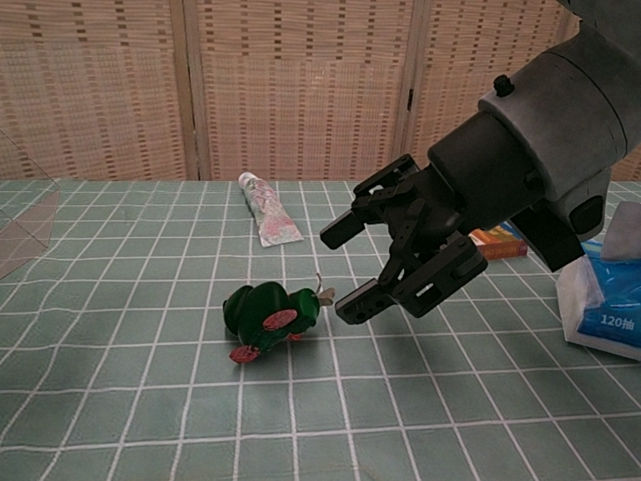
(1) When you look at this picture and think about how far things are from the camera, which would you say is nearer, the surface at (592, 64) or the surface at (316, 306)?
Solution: surface at (592, 64)
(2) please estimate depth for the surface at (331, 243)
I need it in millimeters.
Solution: 368
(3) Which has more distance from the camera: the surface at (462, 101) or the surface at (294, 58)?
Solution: surface at (462, 101)
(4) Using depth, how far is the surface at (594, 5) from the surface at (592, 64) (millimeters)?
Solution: 47
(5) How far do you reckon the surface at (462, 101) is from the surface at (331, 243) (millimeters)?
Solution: 865
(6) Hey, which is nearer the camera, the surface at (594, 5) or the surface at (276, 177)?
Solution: surface at (594, 5)
